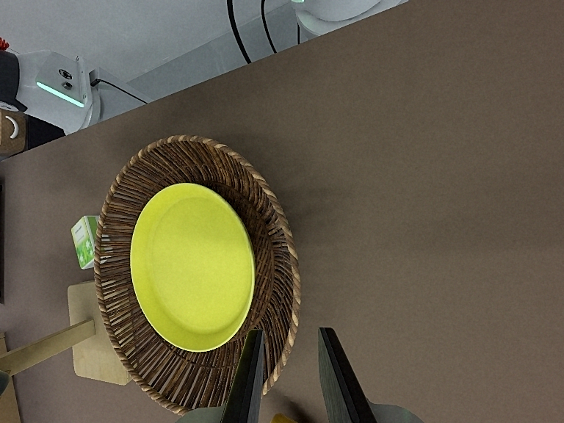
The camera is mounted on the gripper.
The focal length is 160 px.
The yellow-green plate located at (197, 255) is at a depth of 20.0 centimetres.
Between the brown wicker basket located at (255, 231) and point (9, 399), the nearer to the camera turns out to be the brown wicker basket located at (255, 231).
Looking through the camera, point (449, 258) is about 12.9 centimetres away.
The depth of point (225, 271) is 18.5 centimetres.
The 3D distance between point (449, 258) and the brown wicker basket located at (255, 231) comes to 16.9 centimetres.
